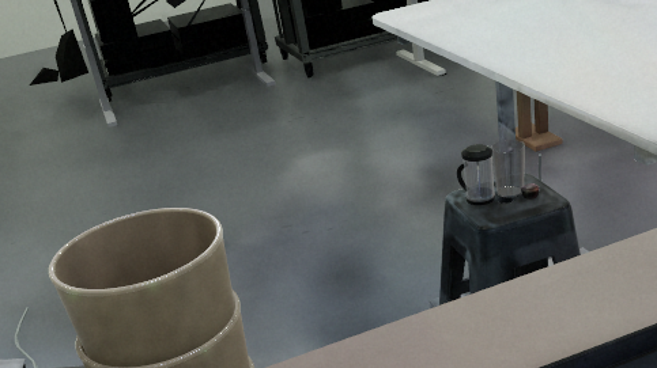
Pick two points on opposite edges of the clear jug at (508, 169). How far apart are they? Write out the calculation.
True size ≈ 14.5 cm
Edges: (508, 140), (508, 197)
Size in the image = 197 − 140 = 57 px
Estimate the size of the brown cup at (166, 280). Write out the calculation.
True size ≈ 8.1 cm
Edges: (68, 313), (226, 261)
Size in the image = √((226 − 68)² + (313 − 261)²) = 166 px
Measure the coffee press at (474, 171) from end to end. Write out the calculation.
True size ≈ 15.0 cm
Edges: (473, 143), (477, 204)
Size in the image = √((477 − 473)² + (204 − 143)²) = 61 px
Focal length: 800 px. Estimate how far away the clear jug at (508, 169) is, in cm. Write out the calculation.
Depth = focal length × true size ÷ size in the image = 800 × 14.5 ÷ 57 = 203.5 cm
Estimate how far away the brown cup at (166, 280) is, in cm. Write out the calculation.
Depth = focal length × true size ÷ size in the image = 800 × 8.1 ÷ 166 = 39.0 cm
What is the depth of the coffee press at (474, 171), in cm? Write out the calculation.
Depth = focal length × true size ÷ size in the image = 800 × 15.0 ÷ 61 = 196.7 cm
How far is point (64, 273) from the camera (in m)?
0.41
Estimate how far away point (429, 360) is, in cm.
72.2
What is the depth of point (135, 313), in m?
0.38
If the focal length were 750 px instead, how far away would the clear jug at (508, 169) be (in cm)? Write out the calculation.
Depth = focal length × true size ÷ size in the image = 750 × 14.5 ÷ 57 = 190.8 cm
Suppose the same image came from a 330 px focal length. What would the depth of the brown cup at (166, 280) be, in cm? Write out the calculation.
Depth = focal length × true size ÷ size in the image = 330 × 8.1 ÷ 166 = 16.1 cm
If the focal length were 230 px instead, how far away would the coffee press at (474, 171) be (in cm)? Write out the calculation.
Depth = focal length × true size ÷ size in the image = 230 × 15.0 ÷ 61 = 56.6 cm
